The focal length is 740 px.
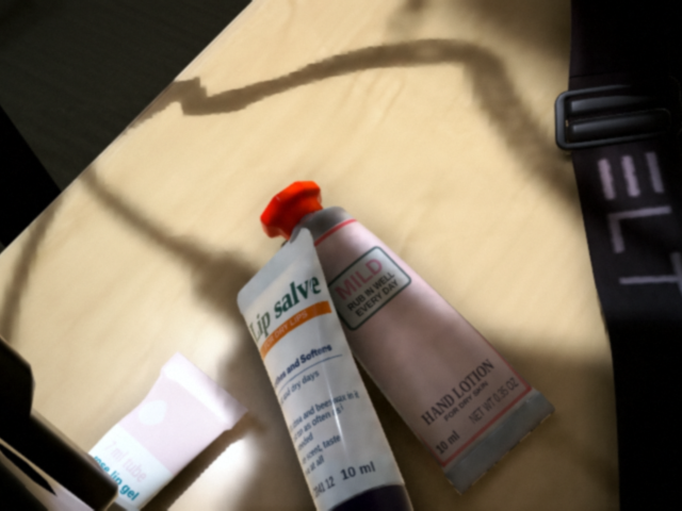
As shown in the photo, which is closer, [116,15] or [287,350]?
[287,350]

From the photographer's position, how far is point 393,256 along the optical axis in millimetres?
178

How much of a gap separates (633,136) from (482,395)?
0.272ft

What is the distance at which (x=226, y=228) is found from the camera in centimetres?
20.0

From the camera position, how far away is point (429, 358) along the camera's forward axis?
0.168 meters

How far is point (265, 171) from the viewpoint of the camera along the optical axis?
8.23 inches

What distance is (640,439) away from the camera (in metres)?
0.141

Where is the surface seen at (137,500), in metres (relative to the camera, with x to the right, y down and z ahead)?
(-0.043, 0.052, 0.157)

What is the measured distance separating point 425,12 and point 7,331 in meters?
0.157

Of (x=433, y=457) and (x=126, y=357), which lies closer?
(x=433, y=457)

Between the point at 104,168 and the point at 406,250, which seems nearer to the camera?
the point at 406,250

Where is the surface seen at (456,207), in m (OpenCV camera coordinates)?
(0.031, -0.013, 0.197)

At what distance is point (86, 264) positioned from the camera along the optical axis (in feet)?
0.650

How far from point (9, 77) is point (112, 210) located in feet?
4.263

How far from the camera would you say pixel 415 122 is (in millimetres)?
213

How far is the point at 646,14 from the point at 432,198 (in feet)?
0.251

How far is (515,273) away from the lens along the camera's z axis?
0.185 m
